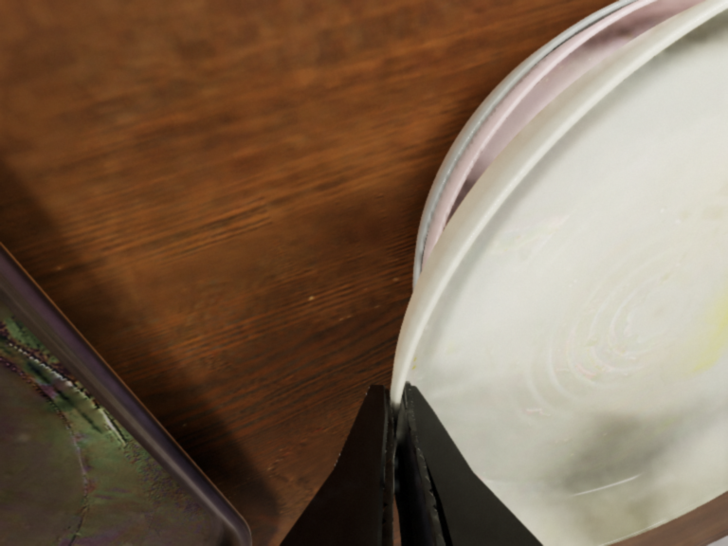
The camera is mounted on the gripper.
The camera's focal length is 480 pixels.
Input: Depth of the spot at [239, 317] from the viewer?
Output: Looks like 18.7 centimetres.
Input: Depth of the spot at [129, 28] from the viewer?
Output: Looks like 13.2 centimetres.
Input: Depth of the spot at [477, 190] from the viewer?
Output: Looks like 9.3 centimetres.
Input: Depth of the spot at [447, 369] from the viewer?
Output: Looks like 13.0 centimetres.
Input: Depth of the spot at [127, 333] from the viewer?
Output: Looks like 17.7 centimetres.
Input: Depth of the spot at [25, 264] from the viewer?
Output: Looks like 15.5 centimetres.
